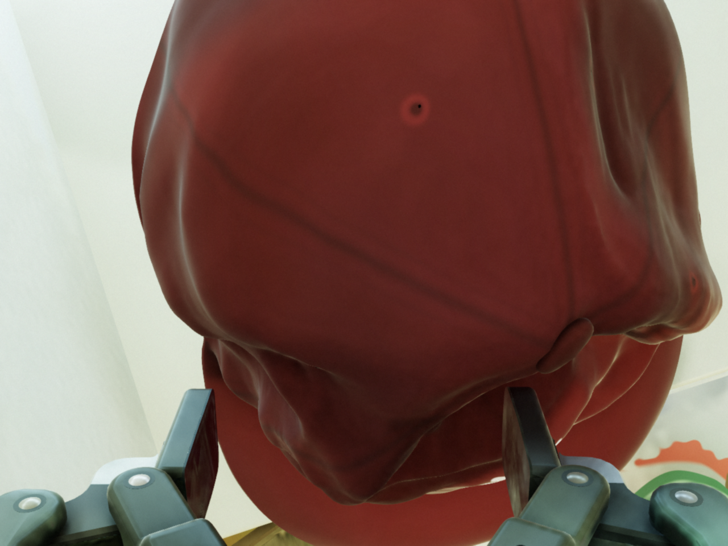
**Looking at this photo, what's the depth of point (469,168)?**
Approximately 0.167 m.

**What's the camera's distance to point (525,199)?**
Approximately 0.164 m.

**quick q: point (187,485) under 0.11 m from the cam? Reply YES or NO.**
NO.

**depth of point (321,392)**
Approximately 0.197 m.

**Report the depth value at point (170,211).**
Approximately 0.212 m.

**Which is at less depth: point (313,515) or point (612,231)?**
Point (612,231).

